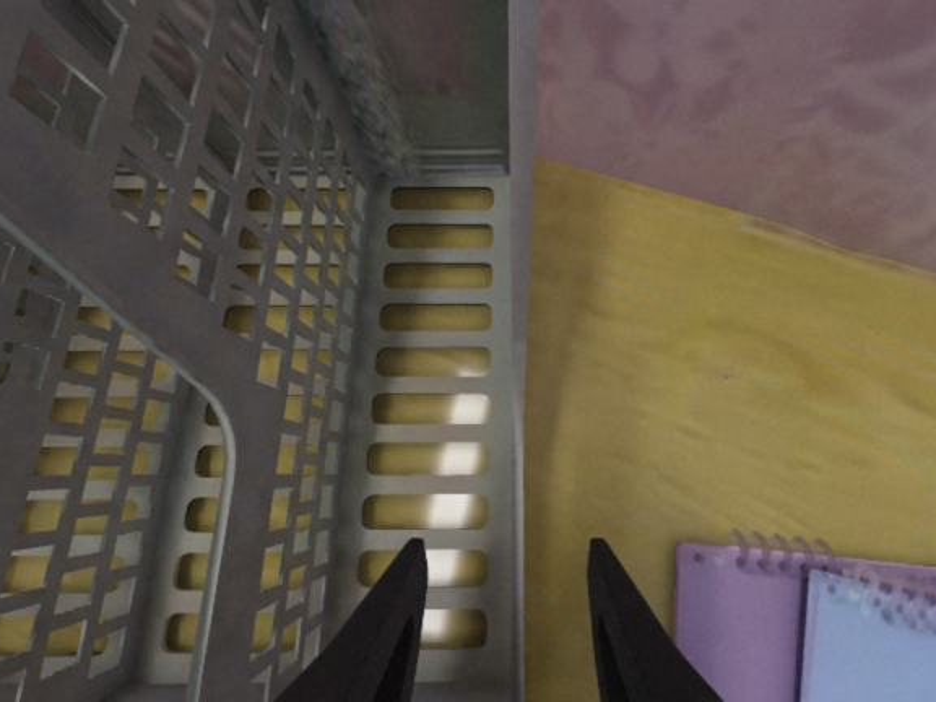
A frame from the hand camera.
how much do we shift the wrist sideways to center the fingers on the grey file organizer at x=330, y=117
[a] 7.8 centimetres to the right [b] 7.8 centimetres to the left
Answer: [b] 7.8 centimetres to the left
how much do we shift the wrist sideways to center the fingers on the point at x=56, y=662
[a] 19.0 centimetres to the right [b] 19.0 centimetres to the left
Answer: [b] 19.0 centimetres to the left
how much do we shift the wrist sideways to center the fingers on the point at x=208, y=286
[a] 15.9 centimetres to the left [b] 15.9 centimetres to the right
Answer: [a] 15.9 centimetres to the left
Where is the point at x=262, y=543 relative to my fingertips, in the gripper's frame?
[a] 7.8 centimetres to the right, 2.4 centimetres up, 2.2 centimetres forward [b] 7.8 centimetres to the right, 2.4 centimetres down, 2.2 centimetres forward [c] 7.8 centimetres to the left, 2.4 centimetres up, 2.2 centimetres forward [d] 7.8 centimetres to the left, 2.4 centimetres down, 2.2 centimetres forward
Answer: [d] 7.8 centimetres to the left, 2.4 centimetres down, 2.2 centimetres forward
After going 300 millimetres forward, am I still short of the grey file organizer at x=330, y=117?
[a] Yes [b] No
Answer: [b] No
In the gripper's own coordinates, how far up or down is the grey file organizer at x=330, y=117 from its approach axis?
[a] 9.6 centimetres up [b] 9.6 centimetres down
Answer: [a] 9.6 centimetres up
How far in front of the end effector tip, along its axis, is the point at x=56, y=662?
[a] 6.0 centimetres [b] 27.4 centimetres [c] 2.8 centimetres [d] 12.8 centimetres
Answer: [c] 2.8 centimetres
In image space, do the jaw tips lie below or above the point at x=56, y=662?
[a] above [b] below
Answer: [a] above
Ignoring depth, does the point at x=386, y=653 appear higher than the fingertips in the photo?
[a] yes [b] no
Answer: [b] no
